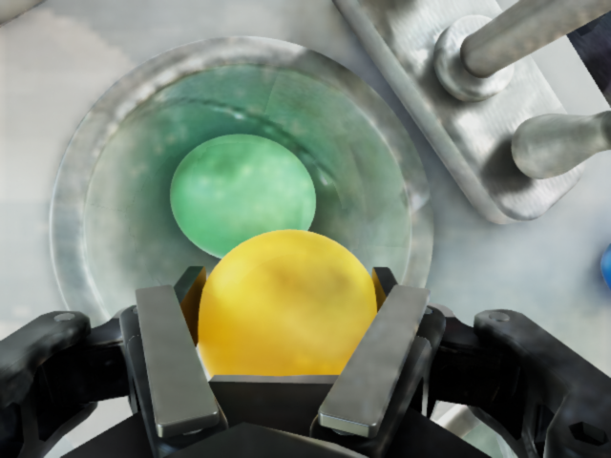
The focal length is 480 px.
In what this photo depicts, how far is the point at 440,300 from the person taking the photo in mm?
232

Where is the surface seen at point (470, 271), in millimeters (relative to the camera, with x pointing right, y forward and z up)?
(80, 236, -21)

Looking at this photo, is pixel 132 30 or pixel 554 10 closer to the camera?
pixel 554 10

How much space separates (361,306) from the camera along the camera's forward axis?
15.3 cm

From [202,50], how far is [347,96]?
6.7 cm

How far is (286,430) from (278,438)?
0.044 meters

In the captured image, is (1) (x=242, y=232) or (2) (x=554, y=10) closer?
(2) (x=554, y=10)

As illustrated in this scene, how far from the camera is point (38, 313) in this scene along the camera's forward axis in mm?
189

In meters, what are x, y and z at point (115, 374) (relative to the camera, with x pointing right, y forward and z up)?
(-0.048, 0.122, -0.037)

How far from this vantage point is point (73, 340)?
0.117m

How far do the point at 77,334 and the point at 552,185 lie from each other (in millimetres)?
211

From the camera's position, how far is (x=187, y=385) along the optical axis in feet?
0.271

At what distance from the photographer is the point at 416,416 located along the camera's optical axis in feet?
0.299

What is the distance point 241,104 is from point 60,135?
8.6 centimetres

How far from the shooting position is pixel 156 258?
9.70 inches

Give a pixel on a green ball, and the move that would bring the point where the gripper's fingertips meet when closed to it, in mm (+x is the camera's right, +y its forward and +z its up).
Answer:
(242,184), offset (-22, 30, 41)

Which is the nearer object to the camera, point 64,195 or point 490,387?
point 490,387

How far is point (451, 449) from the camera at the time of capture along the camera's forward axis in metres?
0.082
